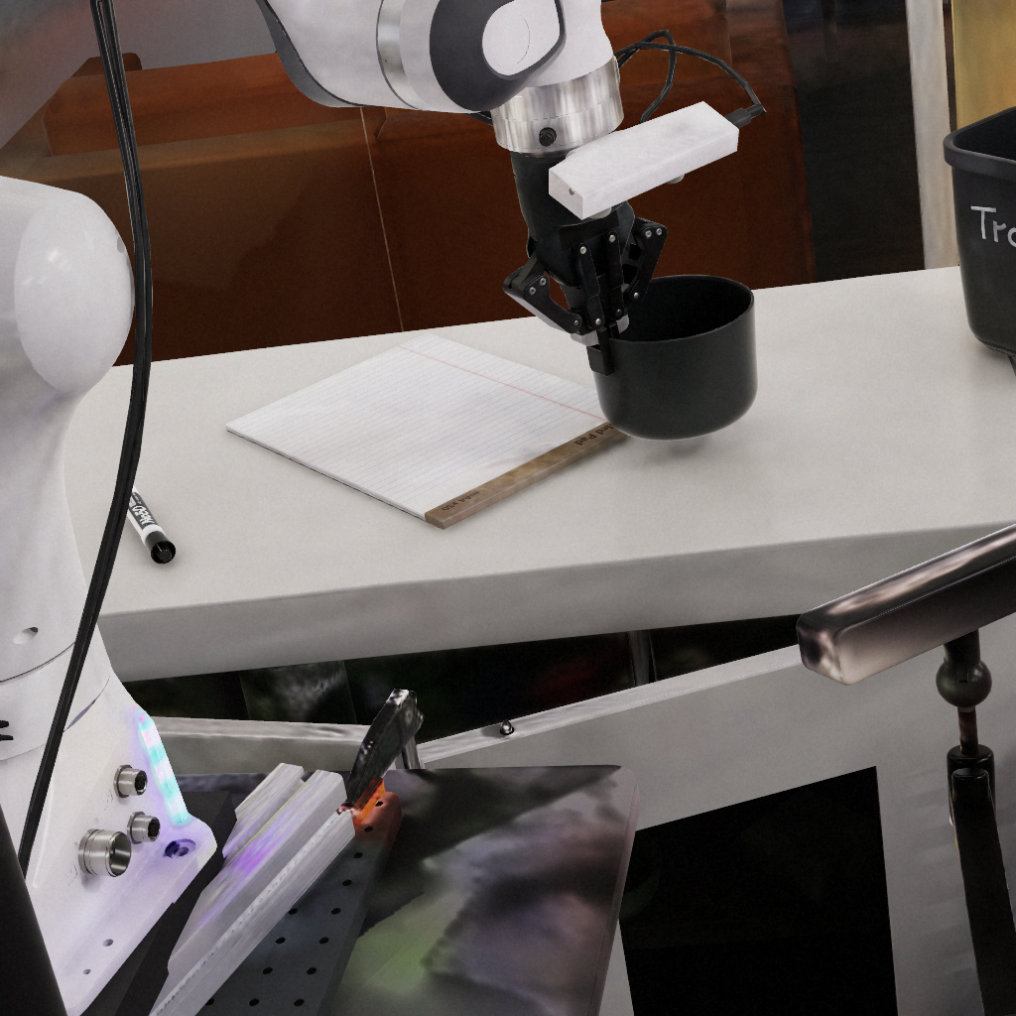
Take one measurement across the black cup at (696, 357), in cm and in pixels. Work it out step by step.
Actual span ≈ 11.0 cm
Endpoints: (612, 357), (757, 357)
Apparent span = 757 - 612 = 145 px
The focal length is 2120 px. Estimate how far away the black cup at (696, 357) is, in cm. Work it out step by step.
Distance from the camera = focal length * actual span / apparent span = 2120 * 11.0 / 145 = 160.8 cm
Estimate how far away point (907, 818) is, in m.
1.503
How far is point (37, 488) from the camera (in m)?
1.034
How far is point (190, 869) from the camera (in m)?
1.126
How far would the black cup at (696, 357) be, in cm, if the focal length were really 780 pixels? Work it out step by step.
Distance from the camera = focal length * actual span / apparent span = 780 * 11.0 / 145 = 59.2 cm
